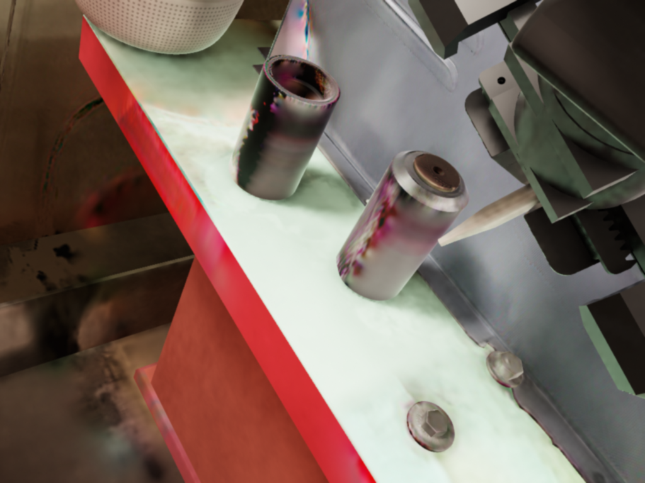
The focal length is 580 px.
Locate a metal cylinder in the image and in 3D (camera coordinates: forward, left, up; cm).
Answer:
[409,236], at (35.3, -5.3, 0.3)

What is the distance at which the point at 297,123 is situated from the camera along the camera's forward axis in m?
0.376

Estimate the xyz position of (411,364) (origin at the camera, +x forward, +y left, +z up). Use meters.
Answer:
(0.374, -0.057, -0.079)

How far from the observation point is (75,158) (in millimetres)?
903

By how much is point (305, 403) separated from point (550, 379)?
0.560 feet

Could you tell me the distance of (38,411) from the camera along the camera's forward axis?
3.323 ft

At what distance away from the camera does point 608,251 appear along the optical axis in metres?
0.208

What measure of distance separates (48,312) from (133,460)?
11.72 inches

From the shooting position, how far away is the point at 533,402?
390 millimetres

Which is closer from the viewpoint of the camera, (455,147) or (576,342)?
(576,342)

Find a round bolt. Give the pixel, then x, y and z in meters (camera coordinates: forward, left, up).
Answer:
[431,427], at (0.337, -0.063, -0.108)

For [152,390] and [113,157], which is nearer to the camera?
[113,157]

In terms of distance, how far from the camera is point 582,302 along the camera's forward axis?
1.204 feet

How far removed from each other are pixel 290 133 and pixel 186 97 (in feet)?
0.441

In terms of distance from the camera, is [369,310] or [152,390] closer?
[369,310]

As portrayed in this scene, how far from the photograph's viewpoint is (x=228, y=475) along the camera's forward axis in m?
0.903

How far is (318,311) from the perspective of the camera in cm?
37.4

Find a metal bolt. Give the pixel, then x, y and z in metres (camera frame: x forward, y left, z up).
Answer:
(505, 370), at (0.388, -0.122, -0.086)

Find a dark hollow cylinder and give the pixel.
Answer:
[292,133]

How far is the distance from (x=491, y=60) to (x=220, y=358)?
597mm

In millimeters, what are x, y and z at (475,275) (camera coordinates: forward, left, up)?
(424, -111, -24)
